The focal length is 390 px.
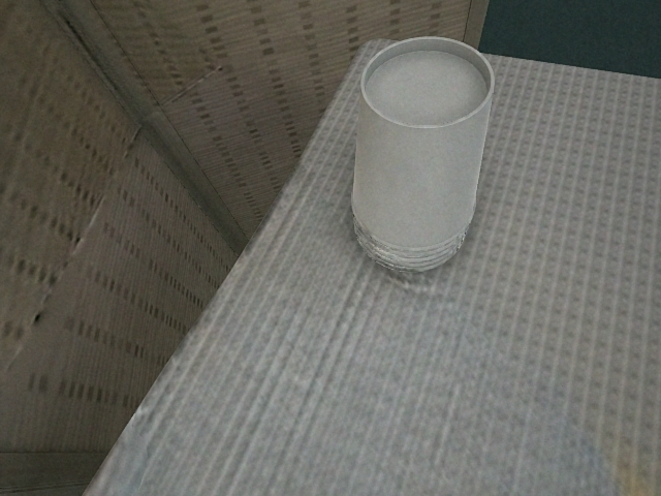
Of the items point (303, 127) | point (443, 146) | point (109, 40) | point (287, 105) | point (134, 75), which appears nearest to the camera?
point (443, 146)

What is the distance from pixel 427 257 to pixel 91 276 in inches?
14.22

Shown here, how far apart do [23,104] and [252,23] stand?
26.4 cm

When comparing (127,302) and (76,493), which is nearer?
(76,493)

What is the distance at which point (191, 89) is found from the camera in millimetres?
529

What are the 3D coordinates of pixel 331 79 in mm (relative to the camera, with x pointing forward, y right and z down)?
(572, 1, -249)

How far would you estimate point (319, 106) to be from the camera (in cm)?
61.2

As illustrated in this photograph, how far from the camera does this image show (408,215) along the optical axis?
0.187m

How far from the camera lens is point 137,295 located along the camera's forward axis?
489mm

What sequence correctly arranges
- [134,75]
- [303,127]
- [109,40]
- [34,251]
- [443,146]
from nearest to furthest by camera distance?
[443,146] → [34,251] → [109,40] → [134,75] → [303,127]

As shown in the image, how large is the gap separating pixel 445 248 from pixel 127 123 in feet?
1.531

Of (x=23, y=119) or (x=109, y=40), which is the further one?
(x=109, y=40)

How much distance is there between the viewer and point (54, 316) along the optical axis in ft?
1.166

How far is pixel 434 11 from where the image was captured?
0.523 metres

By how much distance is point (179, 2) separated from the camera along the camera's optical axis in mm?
434

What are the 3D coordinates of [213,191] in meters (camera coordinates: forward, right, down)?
(0.713, -0.215, -0.103)

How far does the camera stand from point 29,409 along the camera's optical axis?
0.318 m

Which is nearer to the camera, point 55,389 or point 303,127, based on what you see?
point 55,389

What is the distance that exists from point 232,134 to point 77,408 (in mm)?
422

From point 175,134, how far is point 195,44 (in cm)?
14.8

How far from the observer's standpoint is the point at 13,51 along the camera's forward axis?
1.123 ft

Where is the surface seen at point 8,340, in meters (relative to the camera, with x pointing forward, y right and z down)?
(0.307, -0.255, 0.073)

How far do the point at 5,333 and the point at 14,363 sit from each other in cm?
2.6
